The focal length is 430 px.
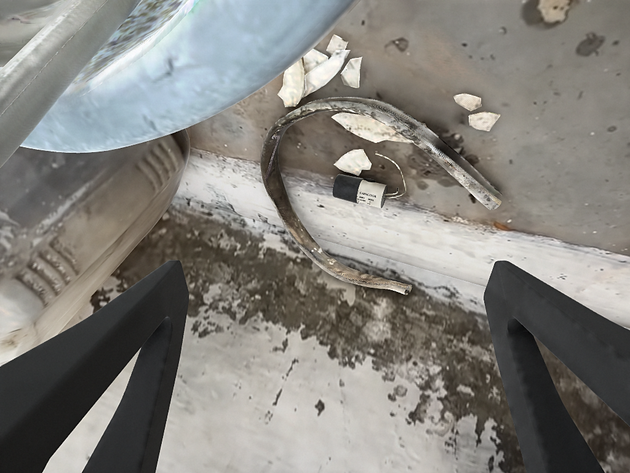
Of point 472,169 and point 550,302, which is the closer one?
point 550,302

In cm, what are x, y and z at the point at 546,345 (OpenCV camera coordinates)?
(4.7, 2.2, 8.7)

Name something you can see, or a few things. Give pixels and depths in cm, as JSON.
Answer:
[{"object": "curved strip", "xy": [482, 195], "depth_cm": 41.9}, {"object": "black white capacitor", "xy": [372, 197], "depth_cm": 47.7}, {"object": "flat white shard", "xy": [352, 75], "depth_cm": 40.3}, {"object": "white flake", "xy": [481, 118], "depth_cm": 38.4}]

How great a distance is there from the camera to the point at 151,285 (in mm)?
94

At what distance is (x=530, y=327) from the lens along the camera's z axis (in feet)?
0.305

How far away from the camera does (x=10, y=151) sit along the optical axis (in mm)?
147

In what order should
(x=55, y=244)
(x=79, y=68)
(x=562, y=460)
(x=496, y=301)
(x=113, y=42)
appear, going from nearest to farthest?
(x=562, y=460) < (x=496, y=301) < (x=79, y=68) < (x=113, y=42) < (x=55, y=244)

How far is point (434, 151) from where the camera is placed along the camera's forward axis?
39.5 centimetres

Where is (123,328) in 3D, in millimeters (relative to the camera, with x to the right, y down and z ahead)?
(-36, 17, 80)

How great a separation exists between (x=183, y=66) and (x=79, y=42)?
0.209ft

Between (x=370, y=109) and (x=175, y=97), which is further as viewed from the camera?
(x=370, y=109)

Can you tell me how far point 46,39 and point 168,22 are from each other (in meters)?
0.061

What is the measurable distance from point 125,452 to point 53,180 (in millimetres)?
381

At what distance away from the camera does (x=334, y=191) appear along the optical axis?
49.1 centimetres

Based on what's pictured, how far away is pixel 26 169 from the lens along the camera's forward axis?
387 mm

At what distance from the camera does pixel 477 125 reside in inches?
15.39

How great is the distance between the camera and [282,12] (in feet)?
0.365
